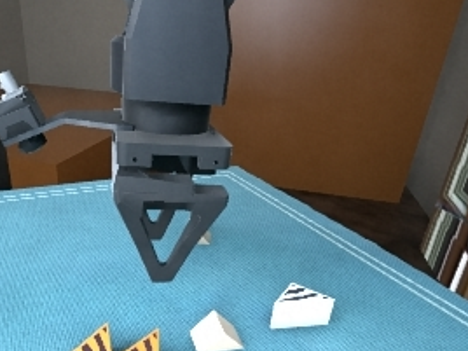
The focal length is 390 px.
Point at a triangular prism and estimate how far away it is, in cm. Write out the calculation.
Position in the image: (217, 339)
Endpoints: (191, 335), (235, 328)
Span in pixels = √((235 − 191)² + (335 − 328)²) = 45 px
Real span ≈ 3.9 cm
Depth = focal length × real span / span in pixels = 390 × 3.9 / 45 = 33.8 cm
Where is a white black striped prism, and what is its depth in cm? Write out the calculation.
Position in the image: (295, 304)
Endpoints: (302, 286), (302, 326)
Span in pixels = 326 − 286 = 40 px
Real span ≈ 3.6 cm
Depth = focal length × real span / span in pixels = 390 × 3.6 / 40 = 35.1 cm
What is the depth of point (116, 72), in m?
0.223
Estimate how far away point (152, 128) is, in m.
0.229
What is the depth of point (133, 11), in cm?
19.3
